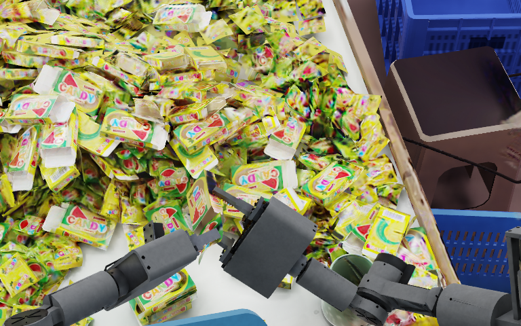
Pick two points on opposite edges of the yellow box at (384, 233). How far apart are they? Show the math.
Real size: about 5.4 cm
Opposite edges: (371, 228), (401, 240)
Size in the image = sqrt((401 - 371)^2 + (240 - 228)^2) = 32 px
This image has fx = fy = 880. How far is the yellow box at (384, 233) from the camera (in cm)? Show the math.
Depth = focal length * real size / size in the image = 880 * 5.4 / 32 = 148.5 cm
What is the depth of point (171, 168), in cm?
160.7
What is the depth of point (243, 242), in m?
1.32
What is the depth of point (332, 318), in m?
1.46
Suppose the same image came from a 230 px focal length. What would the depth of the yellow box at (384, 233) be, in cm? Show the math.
Depth = focal length * real size / size in the image = 230 * 5.4 / 32 = 38.8 cm
